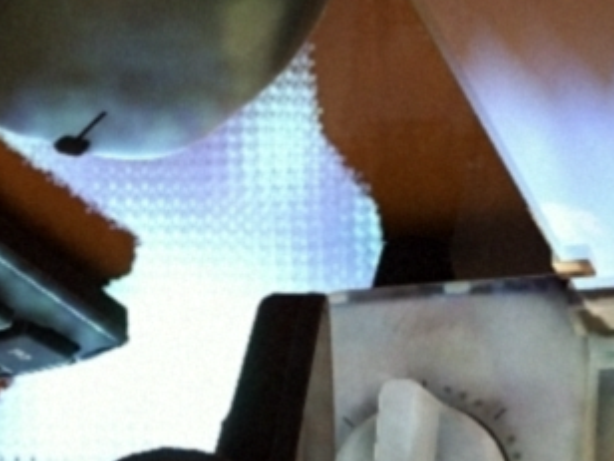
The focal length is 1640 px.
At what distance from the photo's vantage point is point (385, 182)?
340 mm

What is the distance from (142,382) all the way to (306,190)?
0.135m

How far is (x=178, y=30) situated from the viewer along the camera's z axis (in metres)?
0.241

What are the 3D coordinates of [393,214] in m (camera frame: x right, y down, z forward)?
(0.019, -0.003, 0.354)

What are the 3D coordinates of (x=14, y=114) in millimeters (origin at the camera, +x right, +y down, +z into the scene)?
(-48, -19, 272)

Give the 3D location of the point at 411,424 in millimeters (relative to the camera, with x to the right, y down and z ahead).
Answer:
(20, 36, 309)

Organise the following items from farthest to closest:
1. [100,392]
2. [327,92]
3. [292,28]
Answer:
[100,392] → [327,92] → [292,28]

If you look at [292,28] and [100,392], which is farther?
[100,392]

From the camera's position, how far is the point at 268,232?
1.202ft

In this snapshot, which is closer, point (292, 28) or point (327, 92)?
point (292, 28)

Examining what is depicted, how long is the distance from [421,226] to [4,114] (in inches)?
4.52

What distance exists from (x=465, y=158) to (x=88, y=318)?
10.4cm

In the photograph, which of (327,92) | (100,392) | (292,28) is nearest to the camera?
(292,28)

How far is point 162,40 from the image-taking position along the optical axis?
24.3 centimetres

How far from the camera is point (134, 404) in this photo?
1.575 ft

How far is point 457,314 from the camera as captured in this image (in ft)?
1.100

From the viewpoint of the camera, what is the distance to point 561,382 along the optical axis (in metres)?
0.321

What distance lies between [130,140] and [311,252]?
4.14 inches

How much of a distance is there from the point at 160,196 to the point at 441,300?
6.5cm

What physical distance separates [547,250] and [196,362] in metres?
0.119

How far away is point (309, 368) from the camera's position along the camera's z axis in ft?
0.450

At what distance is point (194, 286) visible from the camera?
15.63 inches
